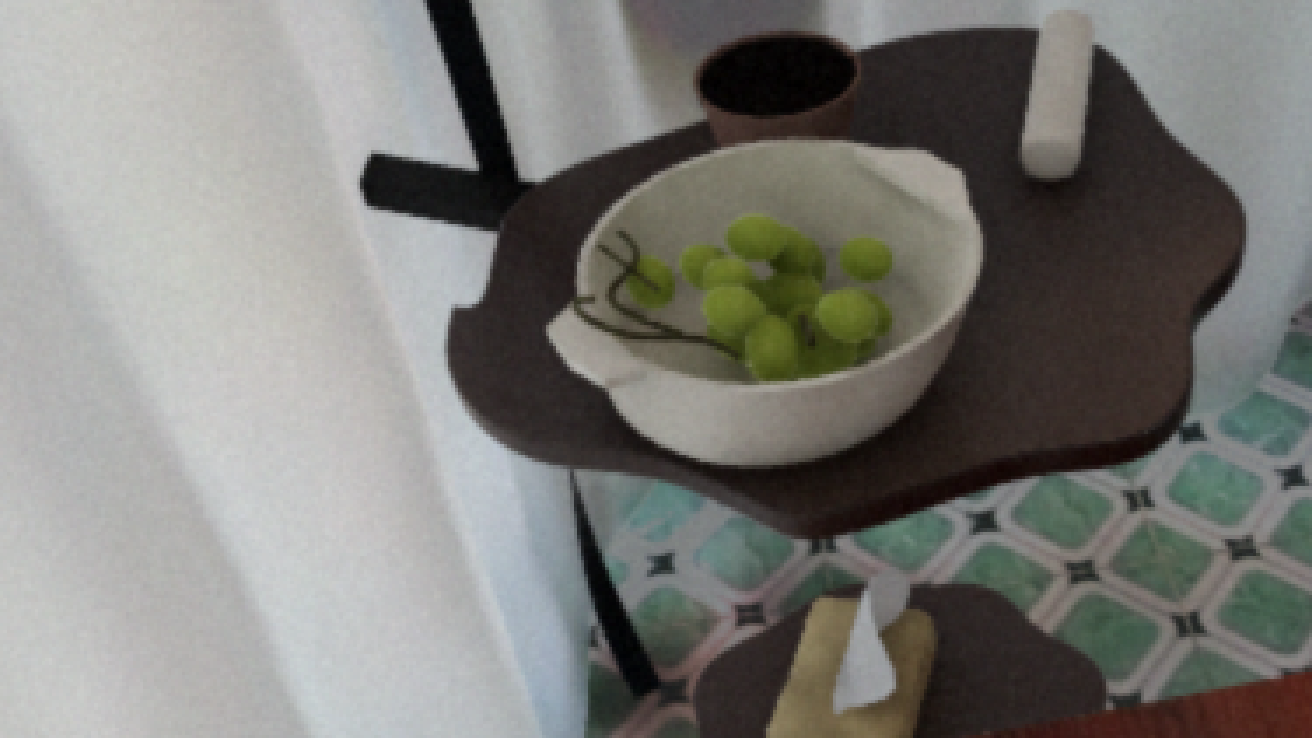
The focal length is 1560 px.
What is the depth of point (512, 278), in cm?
76.4
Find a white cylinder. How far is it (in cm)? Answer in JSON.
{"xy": [1072, 40], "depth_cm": 84.6}
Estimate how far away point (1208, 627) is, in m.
1.371
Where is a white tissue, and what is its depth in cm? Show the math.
Pixel: (893, 589)
Edge pixels: (866, 702), (886, 570)
Size in the image = sqrt((886 - 866)**2 + (702 - 570)**2) = 134 px
Actual size ~ 8.9 cm
Depth = focal length * actual size / size in the image = 1560 * 8.9 / 134 = 103.6 cm
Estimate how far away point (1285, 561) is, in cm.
142.2
